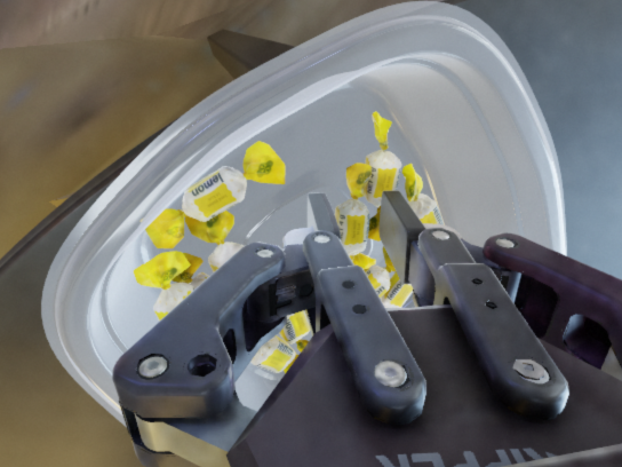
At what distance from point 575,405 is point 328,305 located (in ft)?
0.162

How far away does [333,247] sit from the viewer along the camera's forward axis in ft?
0.397

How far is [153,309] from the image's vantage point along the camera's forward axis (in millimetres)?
158

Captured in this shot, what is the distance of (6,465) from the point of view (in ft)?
0.645

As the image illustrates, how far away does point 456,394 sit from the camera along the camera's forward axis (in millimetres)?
79

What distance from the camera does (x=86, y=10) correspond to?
2.311 feet

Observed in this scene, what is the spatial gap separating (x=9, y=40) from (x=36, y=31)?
48mm

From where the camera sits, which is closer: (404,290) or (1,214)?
(404,290)

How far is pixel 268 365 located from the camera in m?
0.194

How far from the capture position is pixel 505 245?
0.404 ft

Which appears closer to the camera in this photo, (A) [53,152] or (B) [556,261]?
(B) [556,261]

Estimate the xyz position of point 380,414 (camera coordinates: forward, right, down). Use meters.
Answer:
(0.072, 0.012, 0.031)

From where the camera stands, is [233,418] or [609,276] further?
[609,276]

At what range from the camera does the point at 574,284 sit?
0.109 m

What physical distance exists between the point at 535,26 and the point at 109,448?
28.8 cm

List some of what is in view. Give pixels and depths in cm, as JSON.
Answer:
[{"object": "sweet", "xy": [258, 157], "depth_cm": 15.5}]

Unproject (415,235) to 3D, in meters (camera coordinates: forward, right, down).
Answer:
(0.137, 0.034, 0.000)

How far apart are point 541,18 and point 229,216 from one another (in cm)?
15.7
